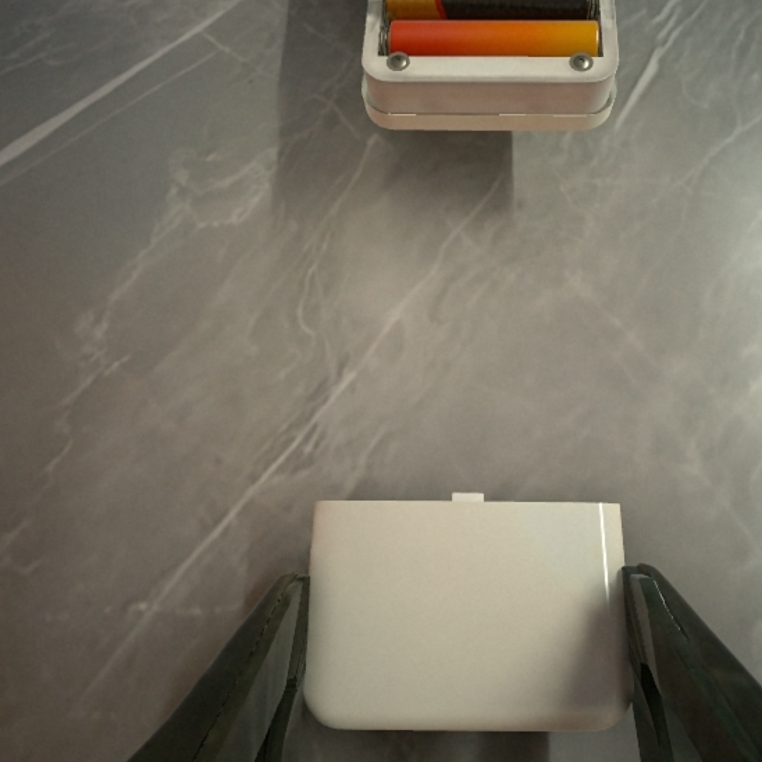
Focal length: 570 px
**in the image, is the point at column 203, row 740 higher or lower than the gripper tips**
lower

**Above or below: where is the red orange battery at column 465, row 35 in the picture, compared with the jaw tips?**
above

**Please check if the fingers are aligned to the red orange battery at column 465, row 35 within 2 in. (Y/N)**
N

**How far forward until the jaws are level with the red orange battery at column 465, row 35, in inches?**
2.8 in

